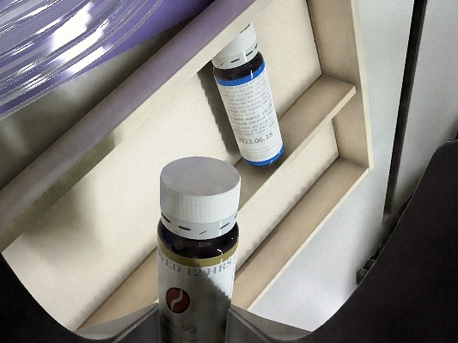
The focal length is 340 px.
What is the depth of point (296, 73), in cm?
20.4
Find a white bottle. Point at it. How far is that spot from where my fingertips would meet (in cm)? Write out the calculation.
Where the fingertips would meet: at (190, 313), depth: about 12.2 cm
White bottle: at (251, 107), depth: about 15.8 cm
Forward = object depth - fingertip depth = 15.8 - 12.2 = 3.6 cm
Right of the fingertips: about 2.8 cm
Down from the fingertips: about -8.2 cm
Total distance = sqrt(forward^2 + right^2 + down^2) = sqrt(3.6^2 + 2.8^2 + (-8.2)^2) = 9.4 cm
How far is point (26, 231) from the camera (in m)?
0.142
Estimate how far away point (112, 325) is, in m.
0.073
